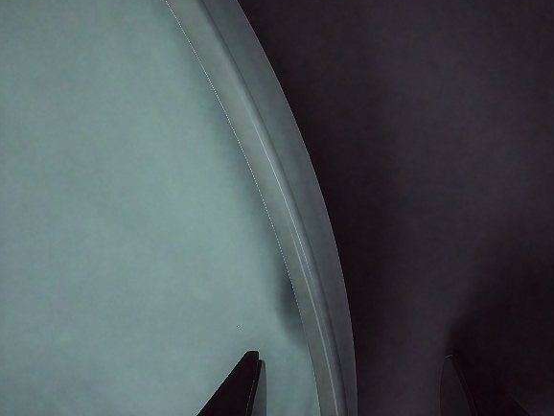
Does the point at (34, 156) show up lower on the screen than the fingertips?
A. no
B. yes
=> A
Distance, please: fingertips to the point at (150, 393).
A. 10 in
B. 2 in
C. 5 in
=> B
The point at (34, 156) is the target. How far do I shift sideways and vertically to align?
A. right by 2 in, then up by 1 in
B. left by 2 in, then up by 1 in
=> B
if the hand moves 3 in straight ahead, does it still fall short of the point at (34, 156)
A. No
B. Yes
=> A
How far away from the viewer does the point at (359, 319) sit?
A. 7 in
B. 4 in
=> B
